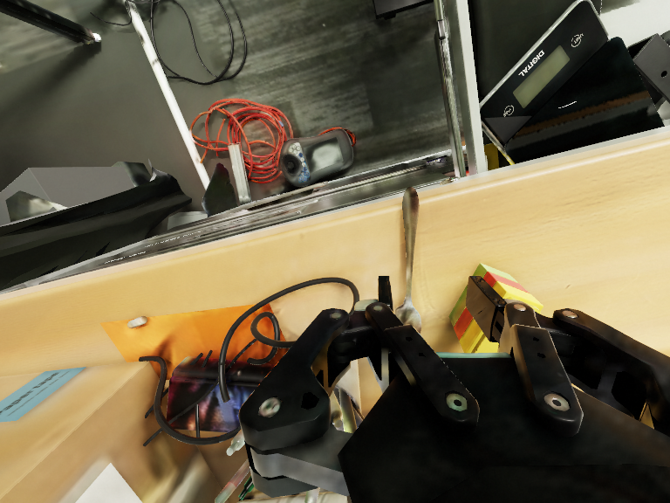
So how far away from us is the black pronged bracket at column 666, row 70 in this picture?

24.0cm

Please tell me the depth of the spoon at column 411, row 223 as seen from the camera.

23.1cm

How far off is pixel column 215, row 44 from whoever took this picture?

107.8cm

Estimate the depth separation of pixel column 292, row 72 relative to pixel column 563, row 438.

99.8cm

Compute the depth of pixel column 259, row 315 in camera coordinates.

27.5cm

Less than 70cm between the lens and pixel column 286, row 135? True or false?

False

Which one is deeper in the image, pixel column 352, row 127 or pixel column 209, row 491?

Pixel column 352, row 127

